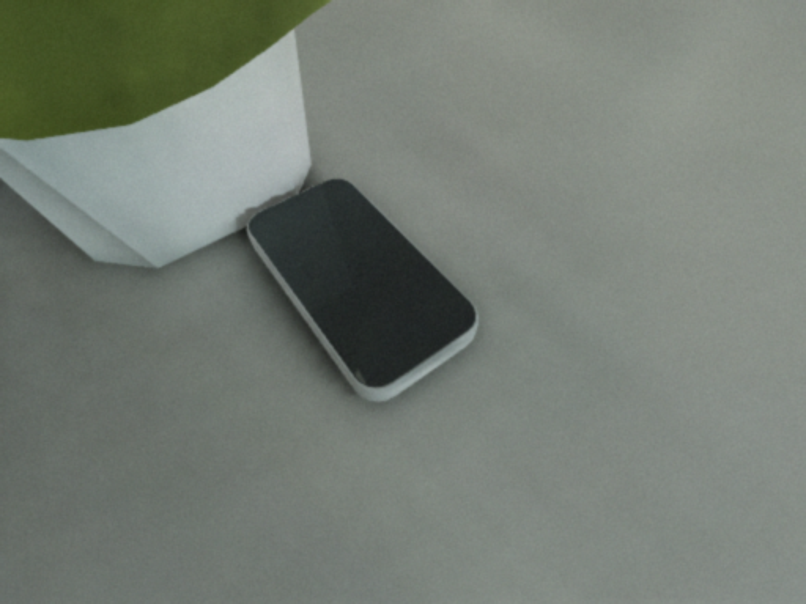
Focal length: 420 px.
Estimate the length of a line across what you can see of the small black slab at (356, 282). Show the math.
Actual size: about 6.2 cm
Opposite edges: (305, 319), (412, 243)
Apparent size = sqrt((412 - 305)^2 + (319 - 243)^2) = 131 px
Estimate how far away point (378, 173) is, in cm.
25.2
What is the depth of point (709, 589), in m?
0.135
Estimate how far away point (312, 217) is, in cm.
21.2
